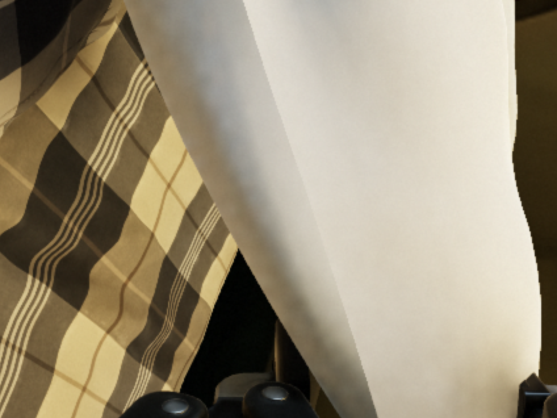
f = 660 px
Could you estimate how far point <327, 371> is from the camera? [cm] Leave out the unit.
11.7
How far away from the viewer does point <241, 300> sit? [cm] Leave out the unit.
176.4
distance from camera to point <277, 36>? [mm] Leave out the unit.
122
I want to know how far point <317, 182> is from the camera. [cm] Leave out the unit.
11.8
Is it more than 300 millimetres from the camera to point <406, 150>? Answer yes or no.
no
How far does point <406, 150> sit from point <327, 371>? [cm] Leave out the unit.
4.2
